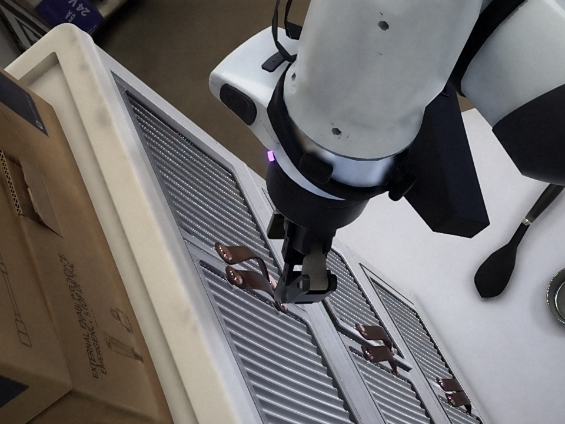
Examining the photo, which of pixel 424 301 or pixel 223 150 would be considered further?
pixel 424 301

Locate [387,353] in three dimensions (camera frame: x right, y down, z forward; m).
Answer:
(0.112, 0.152, 0.928)

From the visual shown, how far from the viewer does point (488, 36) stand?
474 mm

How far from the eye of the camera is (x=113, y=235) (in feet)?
2.12

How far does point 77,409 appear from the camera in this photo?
0.49 meters

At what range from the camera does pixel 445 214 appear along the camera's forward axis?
0.55 meters

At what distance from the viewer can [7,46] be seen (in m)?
2.36

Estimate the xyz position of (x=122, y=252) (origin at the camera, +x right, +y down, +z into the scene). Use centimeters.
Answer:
(-11.6, 2.9, 63.7)

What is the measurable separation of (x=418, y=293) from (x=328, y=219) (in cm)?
85.9

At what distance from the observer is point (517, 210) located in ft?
4.51

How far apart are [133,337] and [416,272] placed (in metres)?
0.90

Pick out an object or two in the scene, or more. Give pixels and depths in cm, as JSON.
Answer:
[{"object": "black spoon", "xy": [492, 287], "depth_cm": 133.3}]

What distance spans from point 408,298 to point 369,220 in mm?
203

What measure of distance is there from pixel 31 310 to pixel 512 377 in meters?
0.95

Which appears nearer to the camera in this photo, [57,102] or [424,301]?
[57,102]

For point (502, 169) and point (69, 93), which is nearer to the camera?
point (69, 93)

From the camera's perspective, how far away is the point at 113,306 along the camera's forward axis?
580 mm

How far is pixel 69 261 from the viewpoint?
560mm
